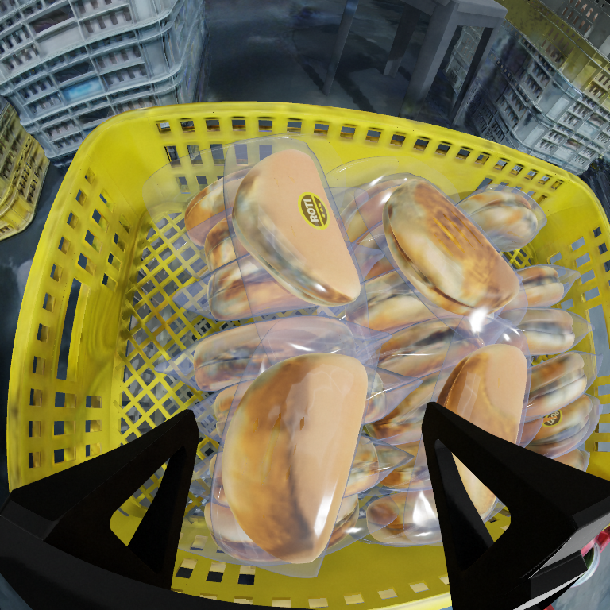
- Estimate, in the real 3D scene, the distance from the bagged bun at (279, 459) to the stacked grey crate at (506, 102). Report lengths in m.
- Around 1.119m.
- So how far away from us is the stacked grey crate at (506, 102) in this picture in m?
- It's 0.700m away.
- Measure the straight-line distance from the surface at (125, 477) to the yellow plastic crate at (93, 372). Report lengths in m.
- roughly 0.256m
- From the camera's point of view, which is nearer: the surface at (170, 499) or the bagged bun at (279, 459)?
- Looks like the surface at (170, 499).
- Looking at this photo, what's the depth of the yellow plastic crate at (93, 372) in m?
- The yellow plastic crate at (93, 372) sits about 0.256m away.
